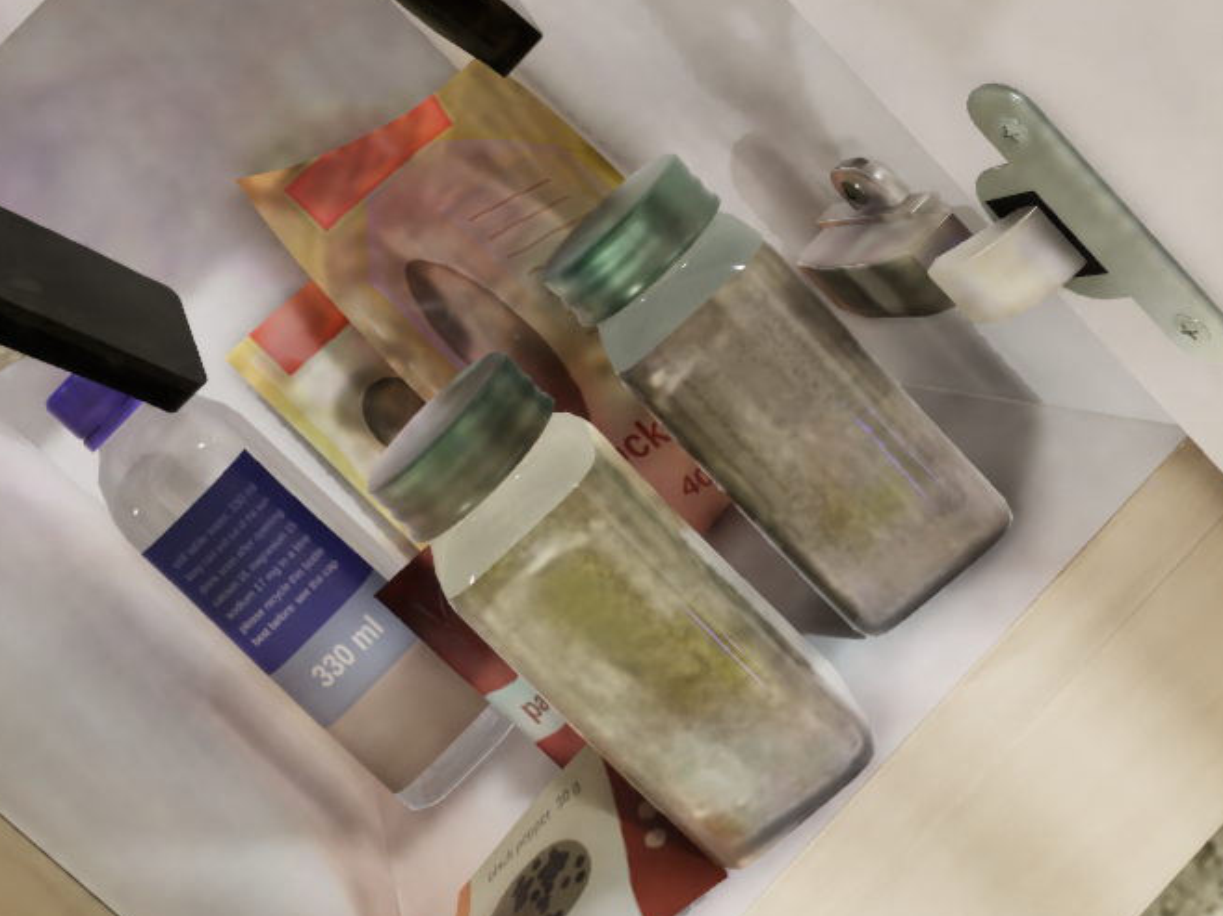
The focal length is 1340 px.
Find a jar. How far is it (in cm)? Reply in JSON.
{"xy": [740, 732], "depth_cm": 27.8}
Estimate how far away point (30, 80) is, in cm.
51.1
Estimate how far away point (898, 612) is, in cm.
31.0
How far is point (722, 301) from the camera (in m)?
0.295
